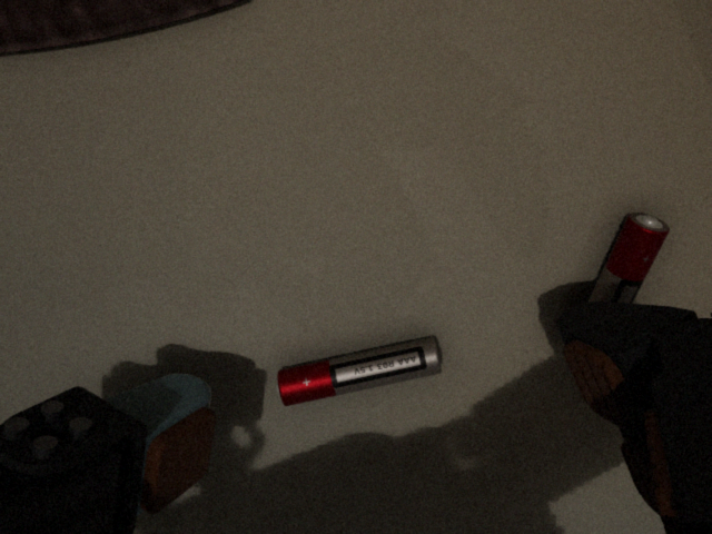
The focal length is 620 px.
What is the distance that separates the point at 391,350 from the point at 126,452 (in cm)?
7.2

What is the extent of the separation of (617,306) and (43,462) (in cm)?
10.9

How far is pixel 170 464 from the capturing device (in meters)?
0.126

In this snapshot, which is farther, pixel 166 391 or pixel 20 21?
pixel 166 391

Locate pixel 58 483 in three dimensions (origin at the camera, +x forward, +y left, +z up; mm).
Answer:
(104, 50, -36)

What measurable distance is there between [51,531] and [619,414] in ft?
0.337

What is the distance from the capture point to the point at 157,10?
0.117m

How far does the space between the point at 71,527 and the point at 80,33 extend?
90 mm

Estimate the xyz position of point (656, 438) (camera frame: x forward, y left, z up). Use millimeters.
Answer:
(90, -43, -25)

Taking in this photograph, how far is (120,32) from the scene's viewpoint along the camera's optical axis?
11.8 centimetres

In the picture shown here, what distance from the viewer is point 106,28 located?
0.385ft

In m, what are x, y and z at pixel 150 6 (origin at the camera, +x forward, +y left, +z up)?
(0.116, 0.038, 0.049)

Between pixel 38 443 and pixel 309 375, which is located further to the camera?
pixel 309 375

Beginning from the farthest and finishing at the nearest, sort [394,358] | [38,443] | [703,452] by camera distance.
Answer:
[394,358] > [38,443] > [703,452]

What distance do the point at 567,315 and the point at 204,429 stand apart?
0.266 ft

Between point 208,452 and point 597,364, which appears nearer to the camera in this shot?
point 597,364

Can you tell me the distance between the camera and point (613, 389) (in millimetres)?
114

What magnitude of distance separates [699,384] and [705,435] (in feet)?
0.038

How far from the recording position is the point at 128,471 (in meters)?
0.122

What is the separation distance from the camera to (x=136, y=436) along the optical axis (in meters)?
0.119

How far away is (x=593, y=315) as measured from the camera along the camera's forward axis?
0.127 metres

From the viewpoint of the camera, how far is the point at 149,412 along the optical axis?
12.8cm

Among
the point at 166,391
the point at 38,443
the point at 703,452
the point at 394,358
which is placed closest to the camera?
the point at 703,452
